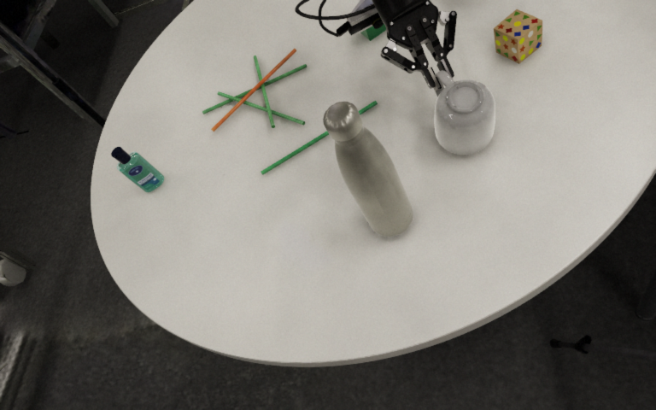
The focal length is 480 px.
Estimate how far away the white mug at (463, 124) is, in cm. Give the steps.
True size ~ 11.5 cm
Edge pixels: (463, 154), (465, 79)
Size in the image = sqrt((465 - 463)**2 + (154 - 79)**2) = 75 px
Distance from the camera = focal length * true size / size in the image = 480 * 11.5 / 75 = 73.6 cm
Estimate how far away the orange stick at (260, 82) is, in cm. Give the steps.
True size ~ 24.5 cm
Edge pixels: (212, 130), (295, 49)
Size in the image = sqrt((295 - 212)**2 + (130 - 49)**2) = 116 px
Distance from the camera = focal length * true size / size in the image = 480 * 24.5 / 116 = 101.4 cm
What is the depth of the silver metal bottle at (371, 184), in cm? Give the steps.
True size ~ 6.7 cm
Edge pixels: (352, 194), (397, 172)
Size in the image = sqrt((397 - 352)**2 + (194 - 172)**2) = 50 px
Distance from the camera = focal length * true size / size in the image = 480 * 6.7 / 50 = 64.3 cm
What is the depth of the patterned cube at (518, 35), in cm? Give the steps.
True size ~ 8.6 cm
Edge pixels: (497, 25), (540, 46)
Size in the image = sqrt((540 - 497)**2 + (46 - 25)**2) = 48 px
Distance from the camera = focal length * true size / size in the image = 480 * 8.6 / 48 = 86.0 cm
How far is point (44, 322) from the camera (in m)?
1.941
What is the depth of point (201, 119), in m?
1.049
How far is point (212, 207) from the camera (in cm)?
89.8
